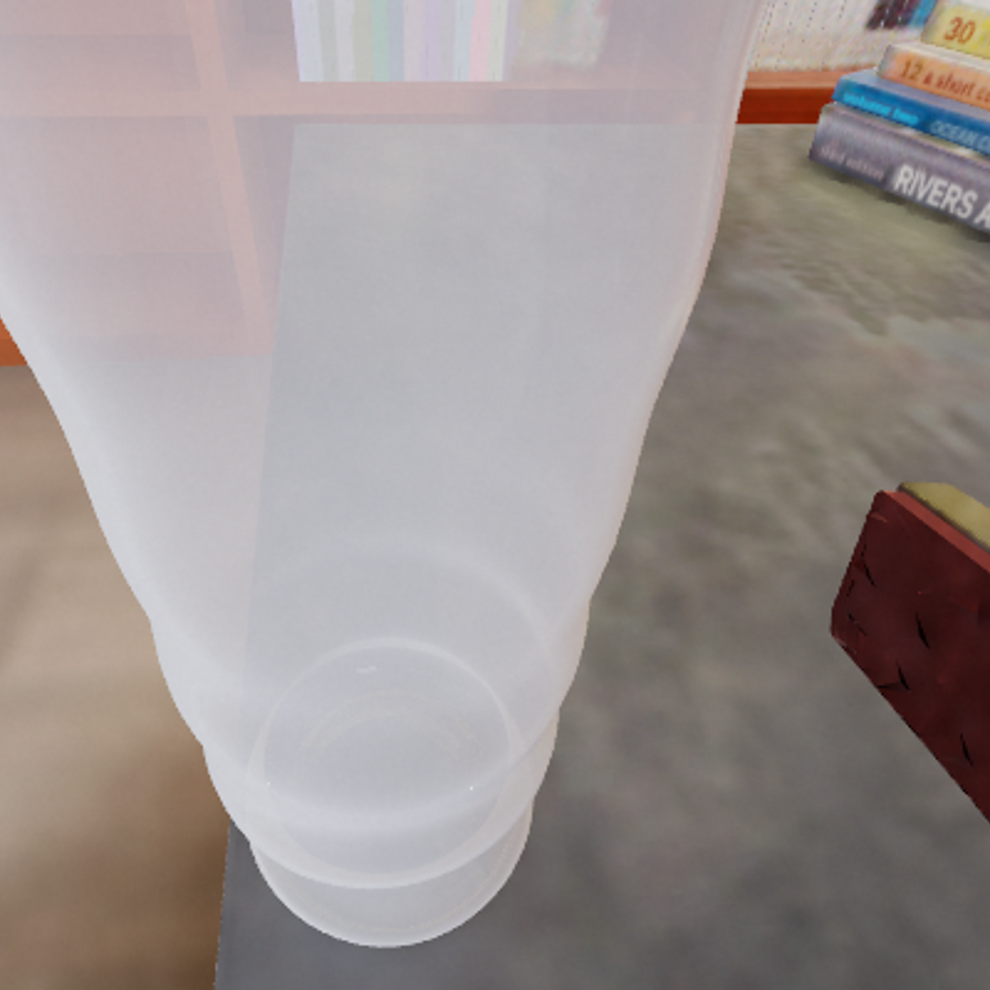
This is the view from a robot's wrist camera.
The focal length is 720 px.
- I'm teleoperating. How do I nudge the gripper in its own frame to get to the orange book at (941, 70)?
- right 250 mm; up 72 mm; forward 357 mm
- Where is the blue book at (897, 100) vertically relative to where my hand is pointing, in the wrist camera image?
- up 59 mm
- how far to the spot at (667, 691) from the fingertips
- 120 mm
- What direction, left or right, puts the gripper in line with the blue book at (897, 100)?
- right
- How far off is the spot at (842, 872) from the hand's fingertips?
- 129 mm
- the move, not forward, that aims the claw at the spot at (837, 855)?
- right 83 mm; down 92 mm
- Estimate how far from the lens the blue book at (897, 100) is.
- 368 mm
